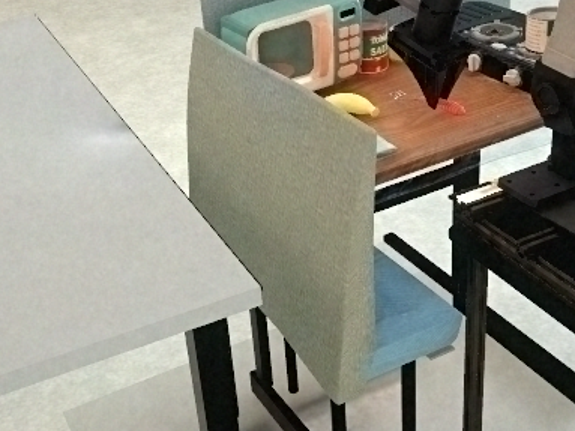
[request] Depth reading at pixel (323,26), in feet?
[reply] Relative to the camera, pixel (323,26) sits at a depth of 5 ft.
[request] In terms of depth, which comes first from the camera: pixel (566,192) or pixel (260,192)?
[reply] In the depth comparison of pixel (566,192) and pixel (260,192), the closer one is pixel (566,192).
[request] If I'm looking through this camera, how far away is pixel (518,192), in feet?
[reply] The depth of pixel (518,192) is 4 ft.
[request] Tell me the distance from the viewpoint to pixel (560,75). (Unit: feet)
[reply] Along the camera's viewing axis, pixel (560,75) is 4 ft out.
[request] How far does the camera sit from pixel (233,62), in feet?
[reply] From where the picture was taken, pixel (233,62) is about 4 ft away.
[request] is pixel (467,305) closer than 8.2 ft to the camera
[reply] Yes.
